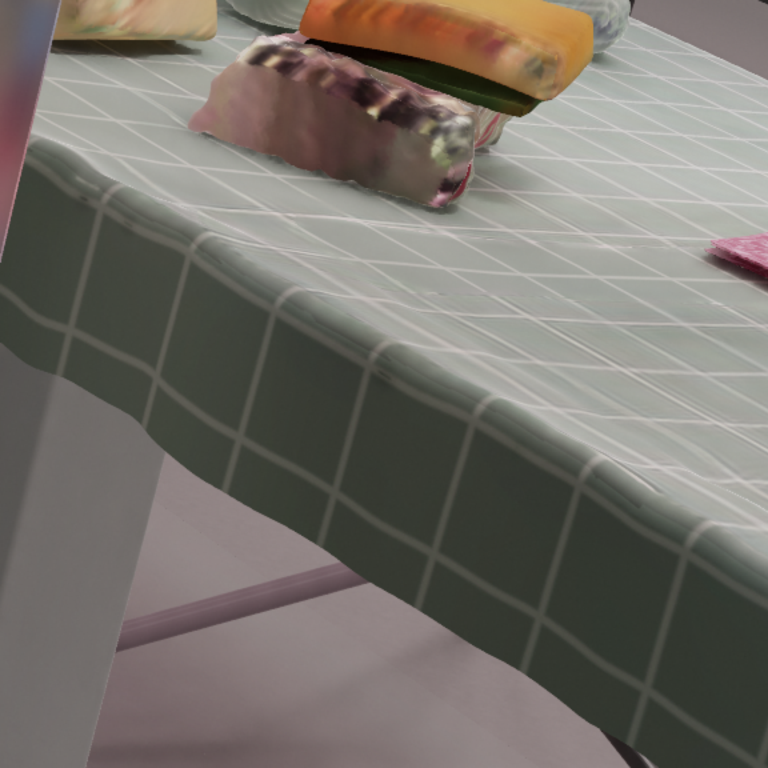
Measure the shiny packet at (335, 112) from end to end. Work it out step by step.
Actual size: about 9.9 cm
Edge pixels: (220, 72), (473, 160)
Apparent size = sqrt((473 - 220)^2 + (160 - 72)^2) = 268 px
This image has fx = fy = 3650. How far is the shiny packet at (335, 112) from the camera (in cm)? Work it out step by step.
Depth = focal length * actual size / apparent size = 3650 * 9.9 / 268 = 134.8 cm
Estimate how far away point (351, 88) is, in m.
1.328
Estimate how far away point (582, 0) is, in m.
1.673
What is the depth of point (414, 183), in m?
1.333
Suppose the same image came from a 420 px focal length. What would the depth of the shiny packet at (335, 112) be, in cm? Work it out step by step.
Depth = focal length * actual size / apparent size = 420 * 9.9 / 268 = 15.5 cm
